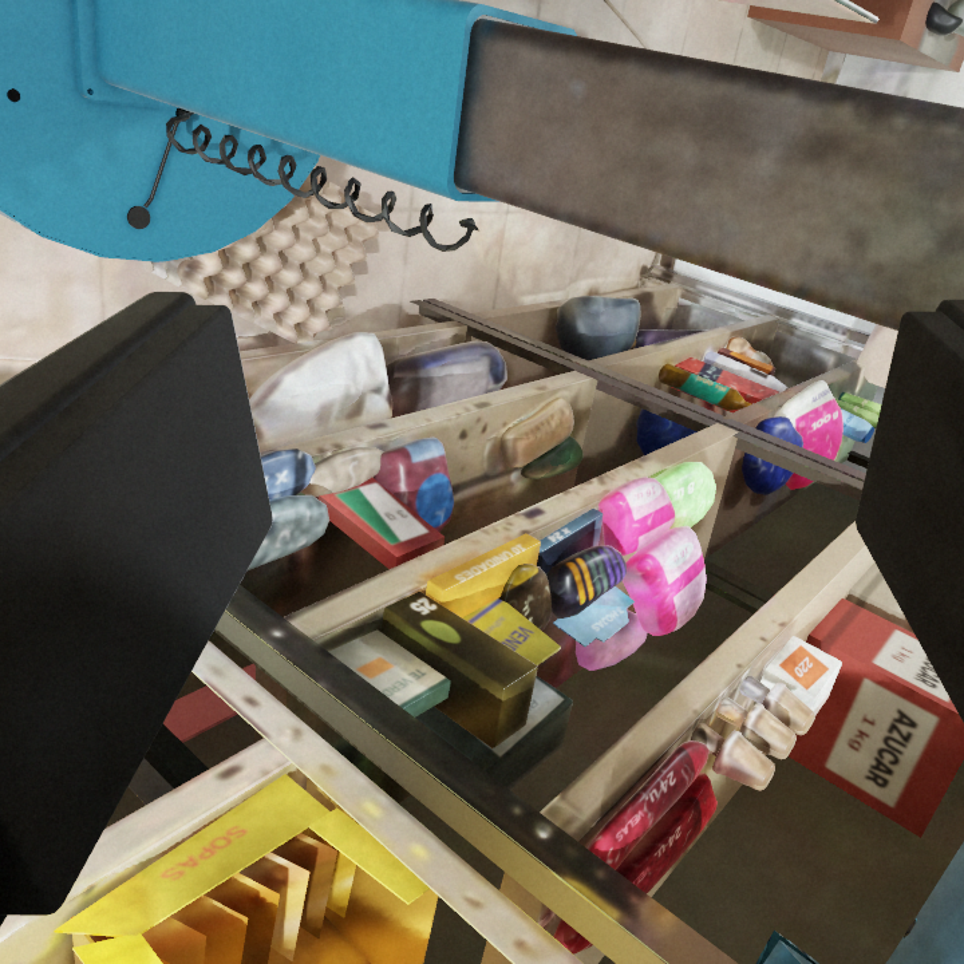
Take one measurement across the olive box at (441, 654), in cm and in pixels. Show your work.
Physical span ~ 17.9 cm
Edges: (382, 612), (527, 716)
Apparent span = sqrt((527 - 382)**2 + (716 - 612)**2) = 178 px
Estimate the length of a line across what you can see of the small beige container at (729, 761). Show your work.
Physical span ~ 8.0 cm
Edges: (697, 725), (766, 787)
Apparent span = sqrt((766 - 697)**2 + (787 - 725)**2) = 93 px
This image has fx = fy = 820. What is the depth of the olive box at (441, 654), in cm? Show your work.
Distance = focal length * physical span / apparent span = 820 * 17.9 / 178 = 82.5 cm
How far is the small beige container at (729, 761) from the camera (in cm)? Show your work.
Distance = focal length * physical span / apparent span = 820 * 8.0 / 93 = 70.5 cm
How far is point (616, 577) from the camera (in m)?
1.059
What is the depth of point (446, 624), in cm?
82.9
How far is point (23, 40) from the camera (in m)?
0.860
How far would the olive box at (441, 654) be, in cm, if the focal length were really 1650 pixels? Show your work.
Distance = focal length * physical span / apparent span = 1650 * 17.9 / 178 = 165.9 cm
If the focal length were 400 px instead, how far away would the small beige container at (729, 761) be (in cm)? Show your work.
Distance = focal length * physical span / apparent span = 400 * 8.0 / 93 = 34.4 cm
